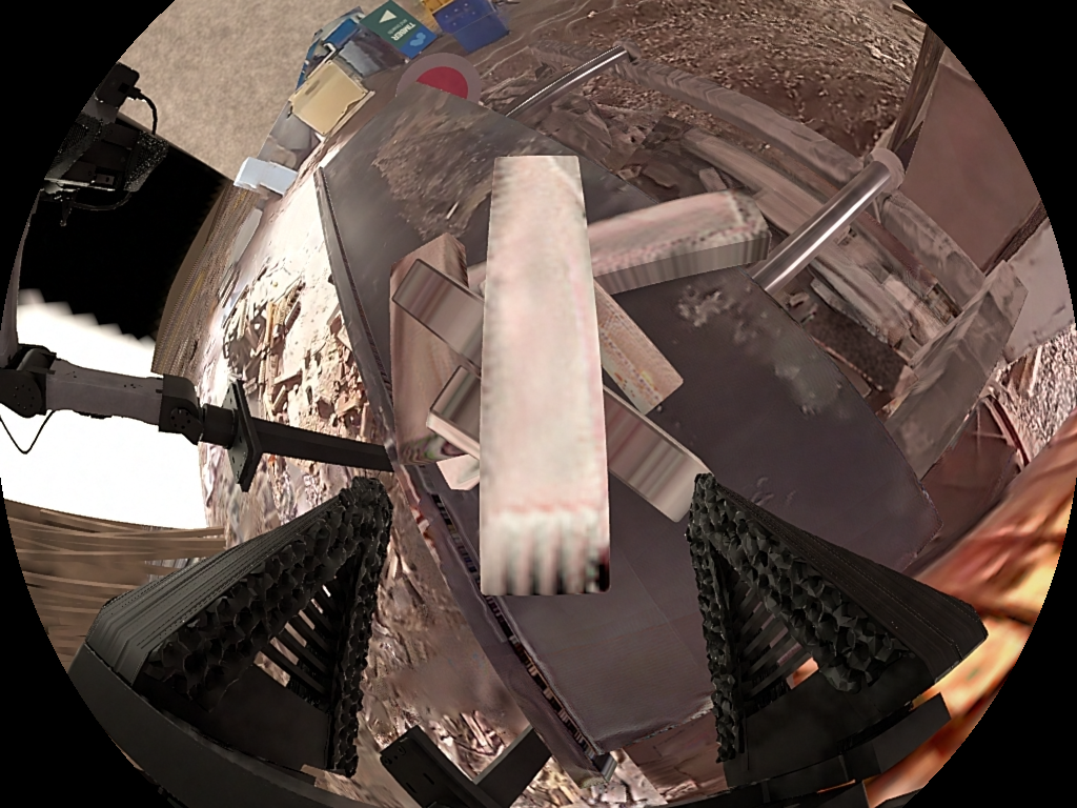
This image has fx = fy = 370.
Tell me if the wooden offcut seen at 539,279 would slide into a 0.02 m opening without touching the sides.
No
